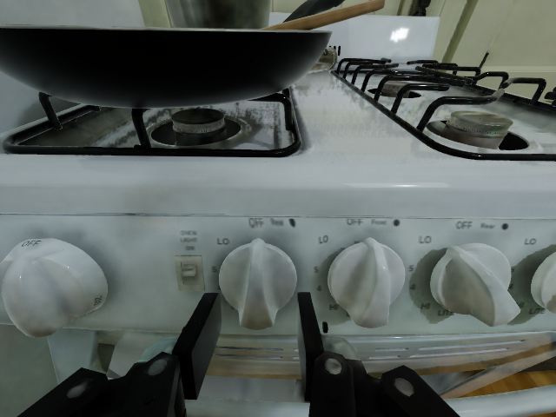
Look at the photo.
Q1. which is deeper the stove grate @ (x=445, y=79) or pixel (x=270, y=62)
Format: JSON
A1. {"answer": "stove grate @ (x=445, y=79)"}

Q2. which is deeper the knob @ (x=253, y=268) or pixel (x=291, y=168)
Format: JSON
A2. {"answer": "pixel (x=291, y=168)"}

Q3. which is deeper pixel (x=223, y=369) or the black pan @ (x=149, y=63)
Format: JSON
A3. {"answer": "pixel (x=223, y=369)"}

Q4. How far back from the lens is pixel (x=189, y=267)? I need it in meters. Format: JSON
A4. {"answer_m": 0.142}

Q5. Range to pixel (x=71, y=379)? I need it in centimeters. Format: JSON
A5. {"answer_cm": 6.3}

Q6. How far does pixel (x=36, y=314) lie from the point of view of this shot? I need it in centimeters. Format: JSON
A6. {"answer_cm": 12.2}

